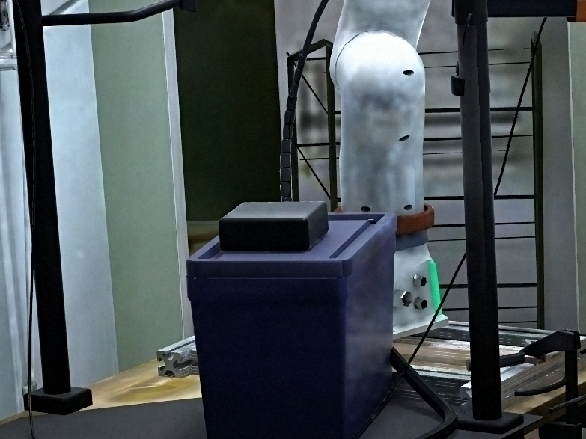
Q: need distance point (144, 409) to the dark blue storage container at pixel (352, 250)
(in m) Answer in JSON.
A: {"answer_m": 0.4}
Q: Let me know the depth of the dark blue storage container at pixel (352, 250). (in m) Answer in JSON.
A: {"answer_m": 3.1}
Q: Need depth of point (397, 385) from the camera. (in m) Answer in JSON.
A: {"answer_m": 3.4}
Q: I need the actual distance from point (397, 385) to the black box at pixel (261, 231), not the on-screen one. (in m) Answer in JSON.
A: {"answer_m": 0.3}
